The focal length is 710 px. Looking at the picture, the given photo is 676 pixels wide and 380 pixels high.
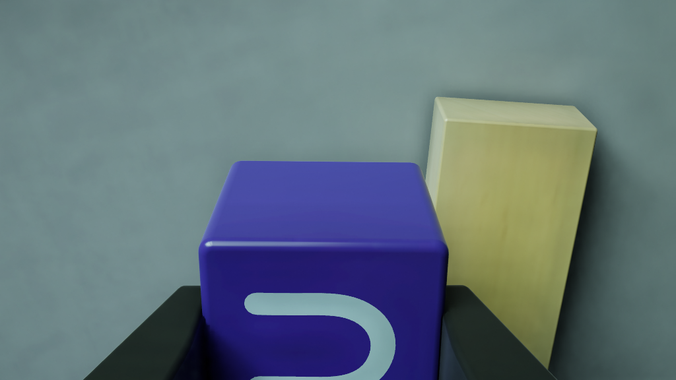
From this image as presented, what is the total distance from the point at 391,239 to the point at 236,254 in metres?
0.018

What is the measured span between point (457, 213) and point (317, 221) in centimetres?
5.9

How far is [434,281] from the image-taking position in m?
0.083

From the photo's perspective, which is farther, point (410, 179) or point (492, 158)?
point (492, 158)

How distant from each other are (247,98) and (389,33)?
3.2 centimetres

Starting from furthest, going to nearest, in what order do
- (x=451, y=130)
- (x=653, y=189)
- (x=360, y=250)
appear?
(x=653, y=189), (x=451, y=130), (x=360, y=250)

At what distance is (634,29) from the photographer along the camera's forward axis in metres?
0.142

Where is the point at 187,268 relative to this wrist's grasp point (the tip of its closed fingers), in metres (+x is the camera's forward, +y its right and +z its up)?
(0.065, -0.031, -0.001)

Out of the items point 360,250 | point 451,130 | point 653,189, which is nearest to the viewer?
point 360,250

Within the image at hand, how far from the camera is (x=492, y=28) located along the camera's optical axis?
142mm

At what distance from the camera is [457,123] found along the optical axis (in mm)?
134

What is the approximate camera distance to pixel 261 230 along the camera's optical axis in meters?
0.084

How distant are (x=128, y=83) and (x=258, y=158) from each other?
0.100 ft

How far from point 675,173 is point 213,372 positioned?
113mm

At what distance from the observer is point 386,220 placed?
8.7 centimetres

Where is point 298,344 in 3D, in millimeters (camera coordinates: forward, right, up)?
(86, -5, -19)

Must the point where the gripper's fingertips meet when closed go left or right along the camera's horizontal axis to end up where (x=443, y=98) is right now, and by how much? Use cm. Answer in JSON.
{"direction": "right", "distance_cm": 2.4}

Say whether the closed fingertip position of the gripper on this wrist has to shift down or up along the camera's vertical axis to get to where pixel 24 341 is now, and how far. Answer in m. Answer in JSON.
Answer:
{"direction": "down", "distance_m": 0.019}

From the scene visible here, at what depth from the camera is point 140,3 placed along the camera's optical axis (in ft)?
0.459

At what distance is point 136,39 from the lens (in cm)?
14.2

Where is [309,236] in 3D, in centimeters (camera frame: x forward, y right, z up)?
(8.3, -0.3, -0.5)

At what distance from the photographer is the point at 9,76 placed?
0.475 ft

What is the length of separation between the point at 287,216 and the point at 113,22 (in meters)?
0.075

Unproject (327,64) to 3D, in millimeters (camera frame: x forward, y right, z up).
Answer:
(144, -2, 25)

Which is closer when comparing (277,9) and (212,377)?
(212,377)

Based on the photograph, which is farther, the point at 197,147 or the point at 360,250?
the point at 197,147

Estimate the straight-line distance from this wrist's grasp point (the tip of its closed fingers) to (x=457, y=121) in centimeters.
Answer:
5.4
